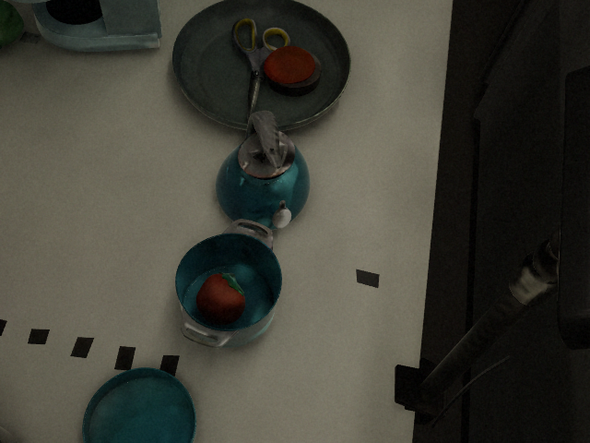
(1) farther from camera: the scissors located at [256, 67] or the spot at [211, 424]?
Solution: Looks like the scissors located at [256, 67].
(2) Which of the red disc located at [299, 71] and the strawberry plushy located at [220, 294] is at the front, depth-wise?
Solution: The strawberry plushy is nearer.
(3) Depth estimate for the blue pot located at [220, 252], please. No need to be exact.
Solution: Somewhere near 70cm.
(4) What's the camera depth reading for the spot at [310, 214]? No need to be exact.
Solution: Roughly 78cm.
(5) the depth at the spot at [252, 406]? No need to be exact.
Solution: Its depth is about 66cm.
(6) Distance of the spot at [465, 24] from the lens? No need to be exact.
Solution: Roughly 206cm.
